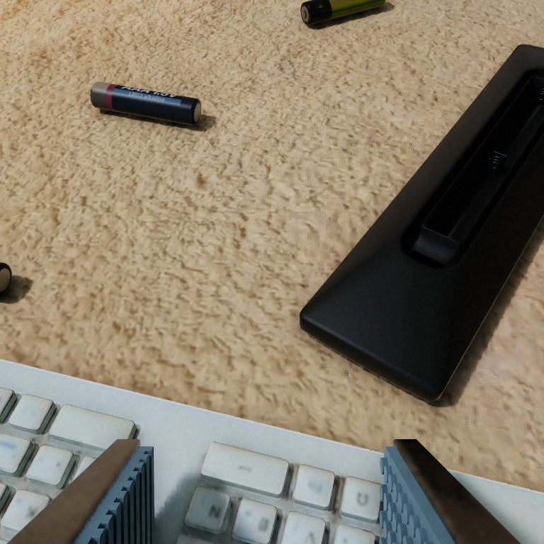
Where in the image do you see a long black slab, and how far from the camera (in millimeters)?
(459,265), 169 millimeters

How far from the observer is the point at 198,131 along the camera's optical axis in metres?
0.235

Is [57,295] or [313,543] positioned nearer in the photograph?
[313,543]

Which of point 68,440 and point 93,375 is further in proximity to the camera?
point 93,375

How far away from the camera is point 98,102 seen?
0.237 metres

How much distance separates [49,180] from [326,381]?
12.5cm

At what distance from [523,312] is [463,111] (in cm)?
10.0

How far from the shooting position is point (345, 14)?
28.8 cm

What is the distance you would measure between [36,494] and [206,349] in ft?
0.197

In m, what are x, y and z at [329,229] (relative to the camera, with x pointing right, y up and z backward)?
(0.019, 0.014, -0.202)

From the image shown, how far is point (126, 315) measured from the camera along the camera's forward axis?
17.9cm

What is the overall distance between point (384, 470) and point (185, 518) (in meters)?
0.043

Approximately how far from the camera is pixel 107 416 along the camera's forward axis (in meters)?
0.139

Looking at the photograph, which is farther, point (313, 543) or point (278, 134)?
point (278, 134)

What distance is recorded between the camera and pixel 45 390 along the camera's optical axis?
146 millimetres

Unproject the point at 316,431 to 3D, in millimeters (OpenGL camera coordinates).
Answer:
(12, -41, -156)

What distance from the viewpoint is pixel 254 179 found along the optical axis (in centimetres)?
21.8

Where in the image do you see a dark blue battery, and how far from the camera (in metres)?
[111,93], 0.234 metres

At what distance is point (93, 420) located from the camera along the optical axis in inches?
5.43
